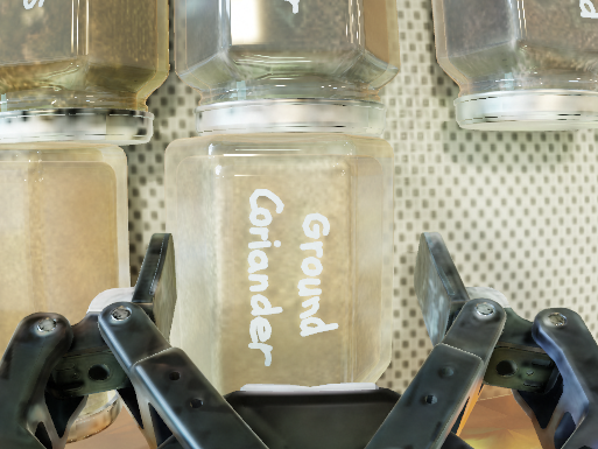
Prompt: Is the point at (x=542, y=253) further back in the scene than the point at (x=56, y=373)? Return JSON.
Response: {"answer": true}

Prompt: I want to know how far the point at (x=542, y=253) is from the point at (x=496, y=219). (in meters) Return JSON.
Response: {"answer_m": 0.028}

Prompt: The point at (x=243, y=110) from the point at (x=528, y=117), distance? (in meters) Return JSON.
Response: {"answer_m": 0.087}

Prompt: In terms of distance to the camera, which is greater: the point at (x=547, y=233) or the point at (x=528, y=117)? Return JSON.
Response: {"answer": "point at (x=547, y=233)"}

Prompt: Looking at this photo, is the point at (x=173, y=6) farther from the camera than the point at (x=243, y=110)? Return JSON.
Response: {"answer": true}

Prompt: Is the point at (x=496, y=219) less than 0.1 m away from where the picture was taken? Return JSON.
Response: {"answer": false}

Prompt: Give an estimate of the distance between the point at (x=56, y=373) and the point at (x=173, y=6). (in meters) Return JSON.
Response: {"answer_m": 0.150}

